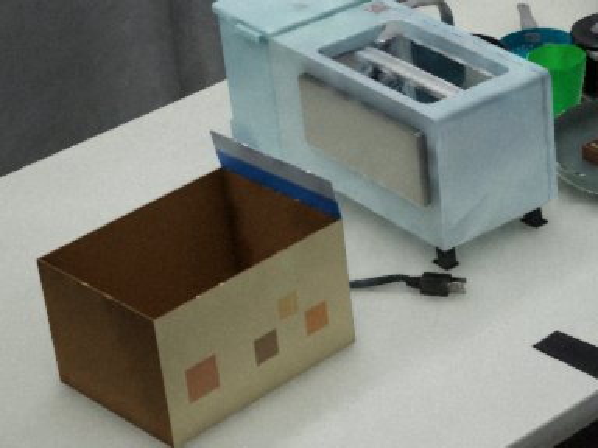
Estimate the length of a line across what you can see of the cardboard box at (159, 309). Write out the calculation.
Physical size ≈ 35.6 cm
Edge pixels: (57, 371), (337, 204)
Size in the image = √((337 - 57)² + (371 - 204)²) = 326 px
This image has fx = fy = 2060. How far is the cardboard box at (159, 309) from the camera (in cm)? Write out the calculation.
Depth = focal length × physical size / size in the image = 2060 × 35.6 / 326 = 225.0 cm
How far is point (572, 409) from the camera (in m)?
2.153
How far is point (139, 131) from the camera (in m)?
2.780
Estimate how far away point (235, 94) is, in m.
2.647
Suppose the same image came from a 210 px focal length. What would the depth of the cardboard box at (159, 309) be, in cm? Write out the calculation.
Depth = focal length × physical size / size in the image = 210 × 35.6 / 326 = 22.9 cm
